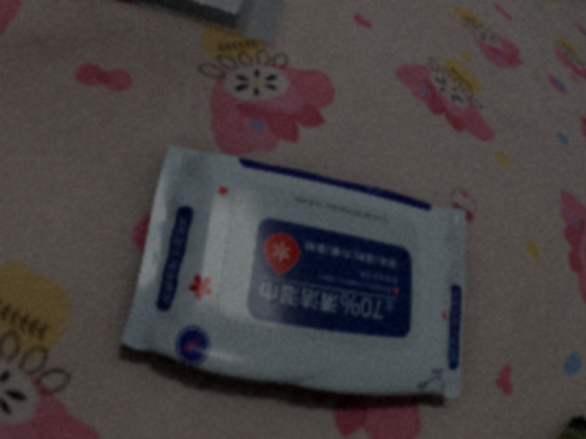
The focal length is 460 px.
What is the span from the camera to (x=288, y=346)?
17.9 cm

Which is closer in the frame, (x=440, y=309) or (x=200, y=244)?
(x=200, y=244)

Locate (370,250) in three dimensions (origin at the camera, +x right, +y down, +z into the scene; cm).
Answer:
(3.5, 1.5, 20.8)

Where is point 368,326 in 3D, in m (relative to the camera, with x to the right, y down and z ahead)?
(0.033, 0.046, 0.193)

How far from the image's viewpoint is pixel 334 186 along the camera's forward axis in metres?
0.218

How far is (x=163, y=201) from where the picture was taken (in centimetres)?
19.4

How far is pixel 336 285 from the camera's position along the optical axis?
7.68 inches

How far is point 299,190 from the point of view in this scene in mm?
209

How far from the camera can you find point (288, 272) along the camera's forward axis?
0.190 meters

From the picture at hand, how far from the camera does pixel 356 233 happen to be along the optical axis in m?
0.210

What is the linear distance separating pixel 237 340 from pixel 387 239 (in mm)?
86

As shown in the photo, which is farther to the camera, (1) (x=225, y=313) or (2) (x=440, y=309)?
(2) (x=440, y=309)

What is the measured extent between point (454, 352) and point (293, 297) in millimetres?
95

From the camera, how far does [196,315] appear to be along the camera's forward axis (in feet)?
0.567

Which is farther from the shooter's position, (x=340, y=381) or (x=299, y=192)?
(x=299, y=192)

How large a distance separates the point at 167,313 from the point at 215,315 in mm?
19
